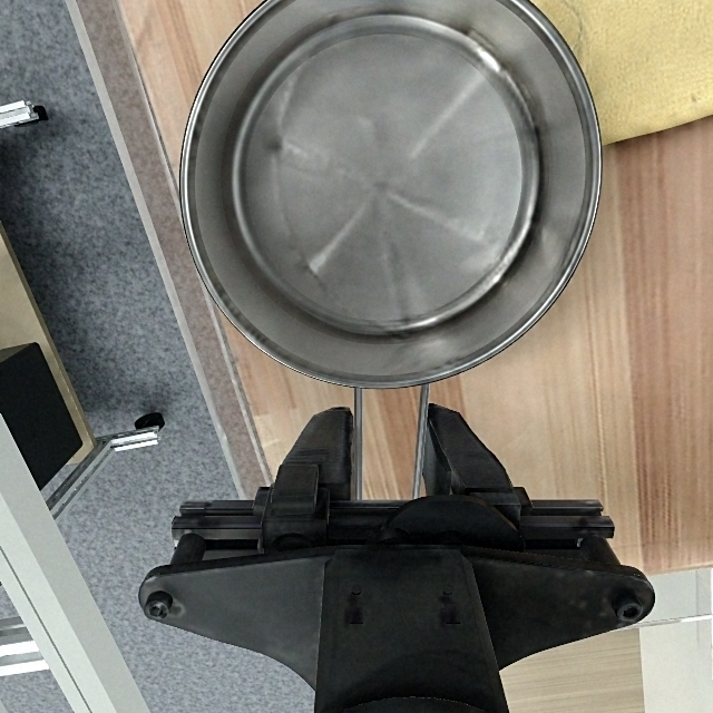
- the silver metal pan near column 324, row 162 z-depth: 16.1 cm
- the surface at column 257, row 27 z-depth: 12.7 cm
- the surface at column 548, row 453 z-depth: 22.4 cm
